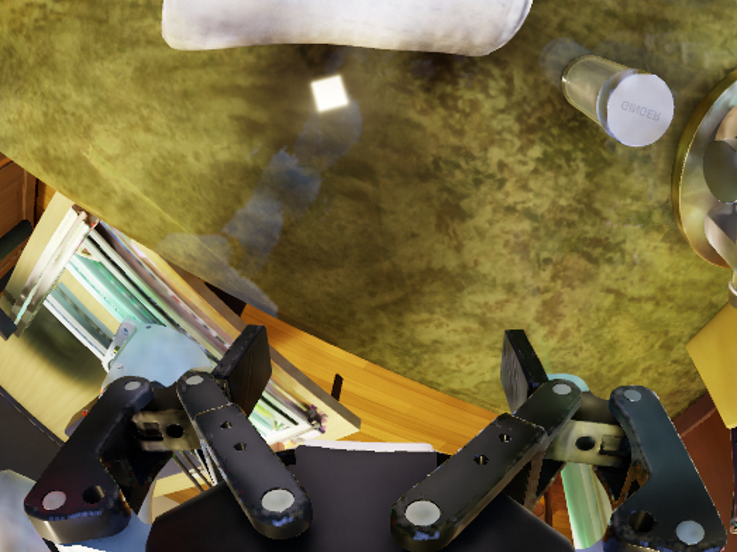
Sideways and up-down adjustment to point the claw at the spice bottle at x=575, y=82? Roughly is fine.
Right by 11 centimetres, then up by 11 centimetres

Are my finger tips less than 10 centimetres off from pixel x=436, y=354? True or false?
False

What distance is the spice bottle at x=575, y=82 from the camera at? Roughly is fine.
About 28 centimetres

does pixel x=443, y=341 fall within 70 centimetres of gripper tips
True or false?
True

